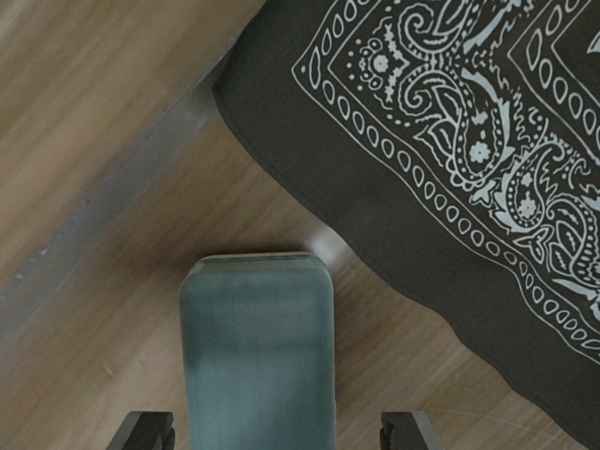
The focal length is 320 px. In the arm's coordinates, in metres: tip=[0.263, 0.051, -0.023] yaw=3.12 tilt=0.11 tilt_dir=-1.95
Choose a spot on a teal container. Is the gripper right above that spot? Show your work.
Teal container: pixel (266, 320)
Spot straight below the gripper: (277, 380)
Error right in the picture ≈ -0.005 m
Error up in the picture ≈ 0.028 m
Picture right, in the arm's axes = (cos(yaw), sin(yaw)) = (cos(3.12), sin(3.12)) = (-1.000, 0.022)
Picture up, in the arm's axes = (-sin(yaw), cos(yaw)) = (-0.022, -1.000)
Move = error right · picture right + error up · picture up = -0.005 · (-1.000, 0.022) + 0.028 · (-0.022, -1.000) = (0.004, -0.028) m
Target = tip + move = (0.263, 0.051) + (0.004, -0.028) = (0.267, 0.023) m
Length of the move = √(0.004² + (-0.028)²) = 0.028 m
Lined up (within 0.02 m)? 0.028 ≥ 0.02, so no
